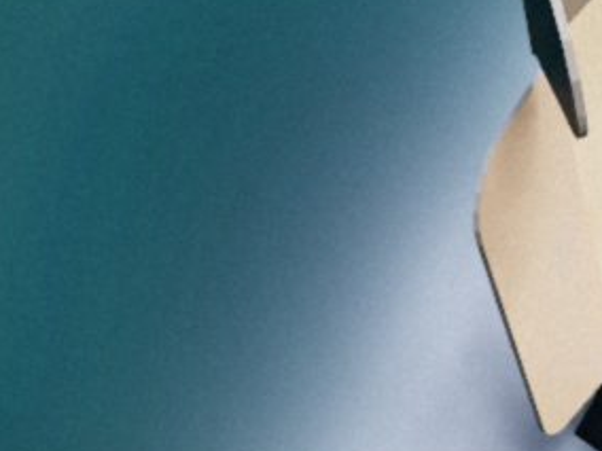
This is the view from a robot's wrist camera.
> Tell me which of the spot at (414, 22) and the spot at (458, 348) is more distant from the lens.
the spot at (414, 22)
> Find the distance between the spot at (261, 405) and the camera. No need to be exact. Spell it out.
twenty-seven centimetres
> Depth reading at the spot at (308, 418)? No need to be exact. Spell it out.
twenty-seven centimetres
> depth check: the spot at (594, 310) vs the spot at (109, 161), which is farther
the spot at (109, 161)
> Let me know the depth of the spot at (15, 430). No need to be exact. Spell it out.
twenty-seven centimetres
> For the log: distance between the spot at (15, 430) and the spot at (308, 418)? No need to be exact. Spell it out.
seven centimetres
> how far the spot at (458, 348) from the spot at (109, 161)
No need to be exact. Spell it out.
eleven centimetres
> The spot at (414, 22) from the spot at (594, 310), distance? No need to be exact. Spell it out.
fifteen centimetres
